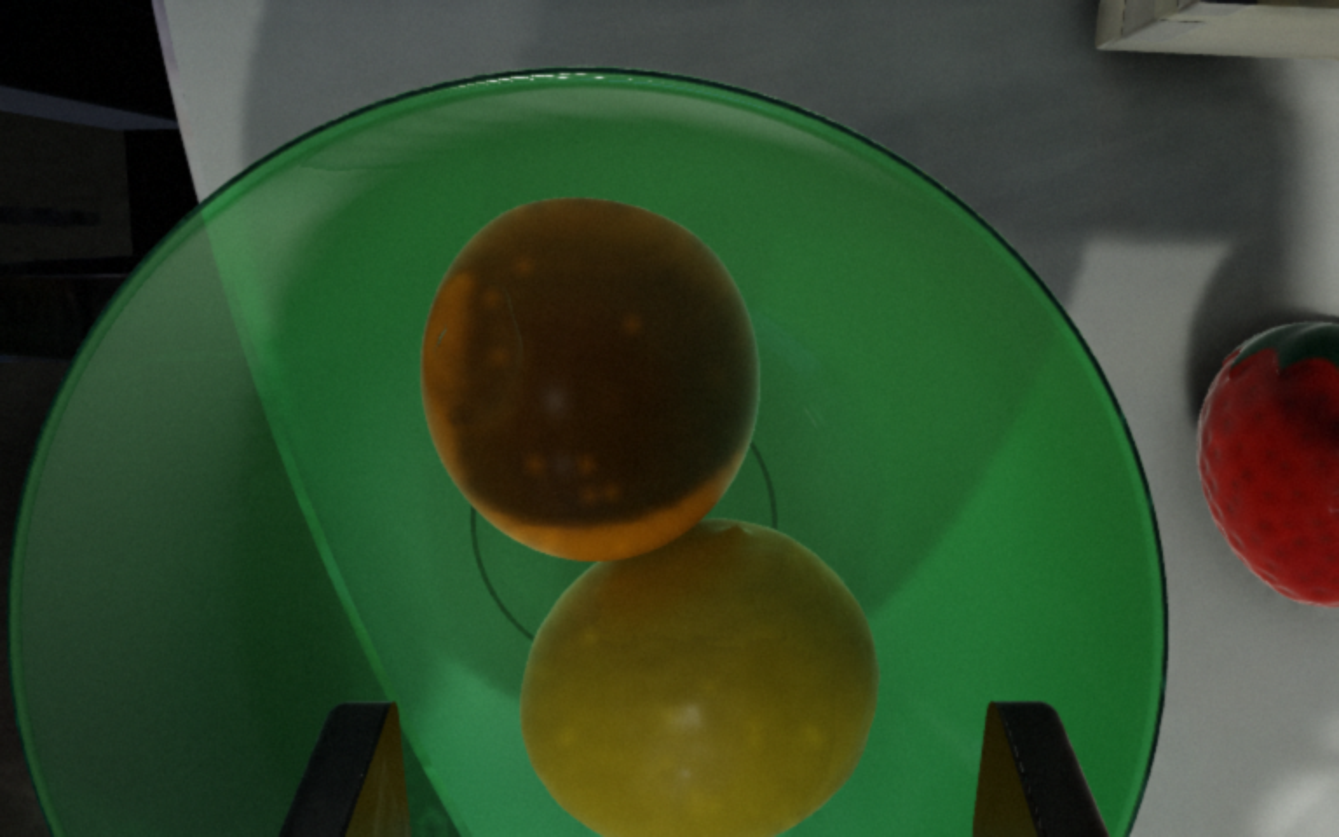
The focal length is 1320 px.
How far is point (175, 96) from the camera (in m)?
0.25
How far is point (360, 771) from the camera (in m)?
0.13
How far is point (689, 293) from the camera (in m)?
0.20
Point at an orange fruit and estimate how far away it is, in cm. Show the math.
Pixel: (562, 299)
Edges: (590, 197), (590, 561)
Size in pixels = 561 - 197 = 364 px
Real size ≈ 5.6 cm
Depth = focal length · real size / size in pixels = 1320 · 5.6 / 364 = 20.3 cm
